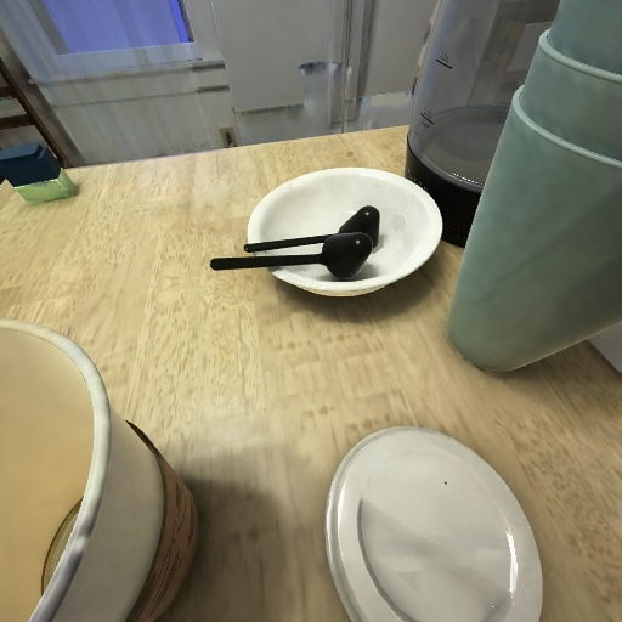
1. How far is the black scoop located at (352, 254) from where the picture was taken?
Around 19.0 centimetres
2. How far away from the viewer does the blue block located at (32, 167) sit?
Around 28.4 centimetres
3. how far the surface at (429, 326) from the green cup located at (591, 91)
Around 14.3 centimetres
4. Find the distance between the green cup located at (591, 91) and the camera.
Around 7.1 centimetres
5. How far is the blue block located at (32, 167) to the black scoop located at (352, 254)?
Around 33.5 centimetres
6. What's farther from the viewpoint: the surface at (293, 535) or the surface at (151, 491)?
The surface at (293, 535)
